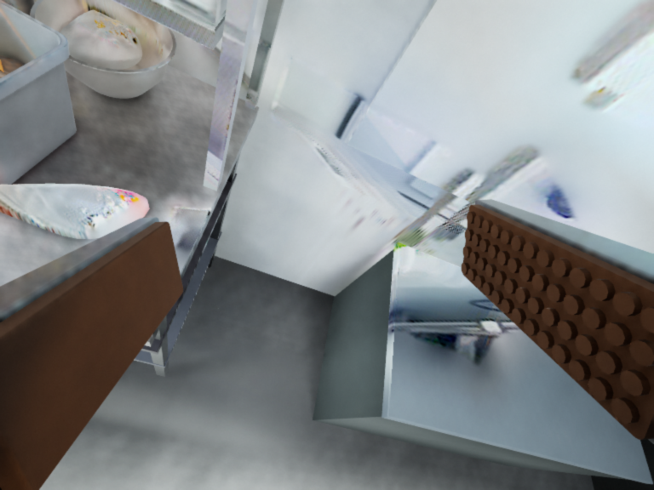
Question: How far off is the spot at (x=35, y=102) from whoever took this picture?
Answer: 478 mm.

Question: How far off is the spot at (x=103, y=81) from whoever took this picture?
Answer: 589 mm.

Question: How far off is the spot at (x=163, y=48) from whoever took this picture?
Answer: 686 mm.

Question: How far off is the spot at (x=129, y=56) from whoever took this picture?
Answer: 628 mm.

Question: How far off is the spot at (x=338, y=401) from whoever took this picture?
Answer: 1219 mm.

